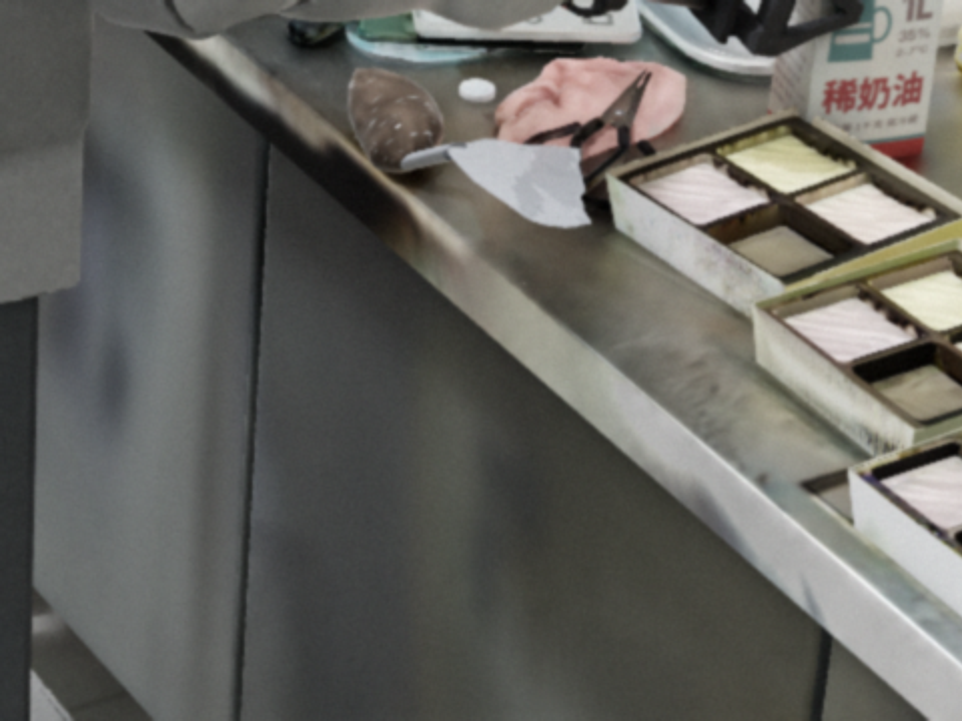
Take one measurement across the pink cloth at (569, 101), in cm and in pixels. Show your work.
Physical size ≈ 13.0 cm
Opposite edges: (505, 100), (685, 103)
Size in the image = √((685 − 505)² + (103 − 100)²) = 180 px
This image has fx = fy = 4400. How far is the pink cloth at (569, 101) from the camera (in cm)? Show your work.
Depth = focal length × physical size / size in the image = 4400 × 13.0 / 180 = 317.8 cm
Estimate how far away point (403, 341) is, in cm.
303.0
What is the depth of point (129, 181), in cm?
333.9
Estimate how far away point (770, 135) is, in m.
2.992
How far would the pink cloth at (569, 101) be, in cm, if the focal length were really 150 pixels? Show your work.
Depth = focal length × physical size / size in the image = 150 × 13.0 / 180 = 10.8 cm
